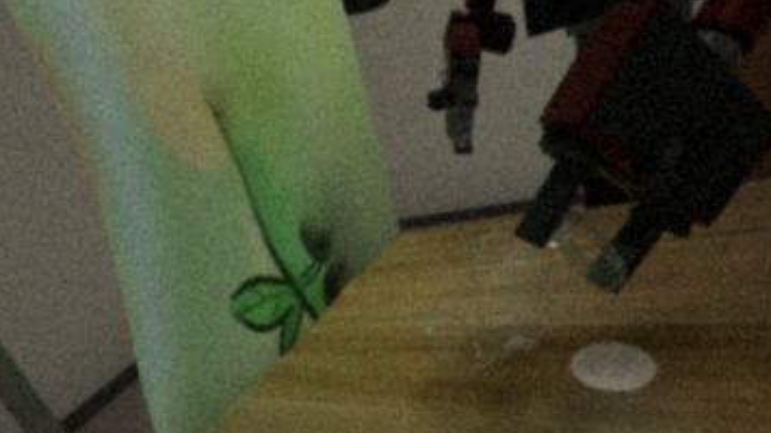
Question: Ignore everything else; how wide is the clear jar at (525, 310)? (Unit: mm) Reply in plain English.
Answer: Looks like 69 millimeters.

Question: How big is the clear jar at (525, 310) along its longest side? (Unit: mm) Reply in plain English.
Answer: 169 millimeters or so.

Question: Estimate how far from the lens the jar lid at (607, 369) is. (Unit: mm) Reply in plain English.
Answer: Roughly 375 millimeters from the viewpoint.

